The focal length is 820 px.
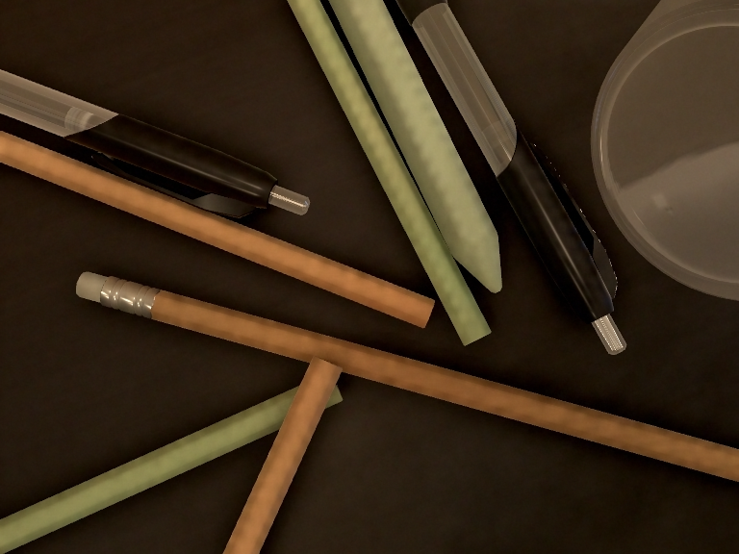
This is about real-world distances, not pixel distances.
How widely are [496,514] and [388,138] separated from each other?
3.73 inches

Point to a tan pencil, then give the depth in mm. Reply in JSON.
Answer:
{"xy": [496, 402], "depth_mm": 191}

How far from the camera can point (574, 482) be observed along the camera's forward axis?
19.6 centimetres

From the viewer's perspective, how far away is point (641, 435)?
0.190m

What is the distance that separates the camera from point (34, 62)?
210mm

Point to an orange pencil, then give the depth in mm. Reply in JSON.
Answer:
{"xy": [184, 220], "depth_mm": 197}

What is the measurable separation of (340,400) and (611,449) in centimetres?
6.7

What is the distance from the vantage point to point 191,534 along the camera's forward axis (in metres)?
0.194

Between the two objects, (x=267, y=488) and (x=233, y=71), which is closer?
(x=267, y=488)

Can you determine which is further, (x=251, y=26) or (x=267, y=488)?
(x=251, y=26)

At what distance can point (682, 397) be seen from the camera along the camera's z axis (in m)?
0.199

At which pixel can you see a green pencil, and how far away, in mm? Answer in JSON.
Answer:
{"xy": [349, 93], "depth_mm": 201}

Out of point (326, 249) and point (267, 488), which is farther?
point (326, 249)

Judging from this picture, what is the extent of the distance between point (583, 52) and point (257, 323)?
0.356 feet

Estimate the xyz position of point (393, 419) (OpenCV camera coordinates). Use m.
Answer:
(0.006, 0.035, 0.198)

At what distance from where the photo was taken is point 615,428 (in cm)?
19.1

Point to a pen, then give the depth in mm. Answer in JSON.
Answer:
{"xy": [569, 251], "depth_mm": 192}

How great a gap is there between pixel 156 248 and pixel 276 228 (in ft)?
0.099

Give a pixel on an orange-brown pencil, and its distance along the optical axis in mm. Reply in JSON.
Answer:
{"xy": [317, 381], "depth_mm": 185}

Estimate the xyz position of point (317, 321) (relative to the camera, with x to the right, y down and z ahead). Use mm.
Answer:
(-13, 11, 201)

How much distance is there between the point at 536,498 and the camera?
19.6cm

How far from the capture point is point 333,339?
0.640ft
